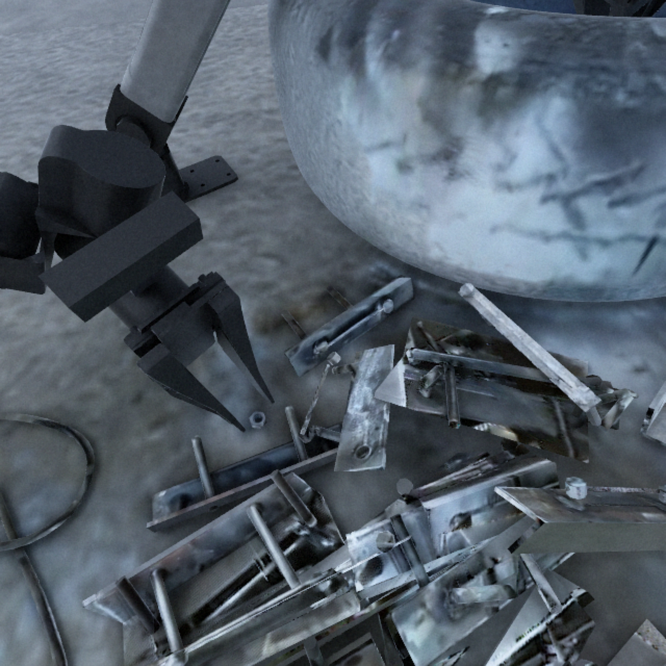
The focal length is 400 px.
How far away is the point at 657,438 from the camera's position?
0.335m

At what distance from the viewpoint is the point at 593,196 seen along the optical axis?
0.927 ft

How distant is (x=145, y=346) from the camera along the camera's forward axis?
0.276 m

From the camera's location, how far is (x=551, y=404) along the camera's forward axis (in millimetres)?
323

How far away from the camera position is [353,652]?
9.20 inches

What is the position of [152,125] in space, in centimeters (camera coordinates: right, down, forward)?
(-20.0, -22.9, 44.3)

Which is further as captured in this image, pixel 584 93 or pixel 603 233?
pixel 603 233

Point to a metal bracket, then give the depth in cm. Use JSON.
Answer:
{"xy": [631, 518], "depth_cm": 24.4}

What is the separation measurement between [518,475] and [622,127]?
23.1 centimetres

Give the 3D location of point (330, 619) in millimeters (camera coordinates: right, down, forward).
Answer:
(-2, 175, 244)

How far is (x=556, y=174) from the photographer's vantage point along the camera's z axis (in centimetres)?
27.8

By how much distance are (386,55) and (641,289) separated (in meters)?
0.298

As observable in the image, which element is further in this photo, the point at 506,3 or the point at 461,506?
the point at 506,3

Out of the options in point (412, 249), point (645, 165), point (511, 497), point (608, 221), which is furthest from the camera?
point (412, 249)

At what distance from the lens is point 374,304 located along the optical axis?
1.333 ft

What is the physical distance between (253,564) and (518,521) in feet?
0.631

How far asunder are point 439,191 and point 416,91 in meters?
0.075

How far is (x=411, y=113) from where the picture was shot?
0.297 meters
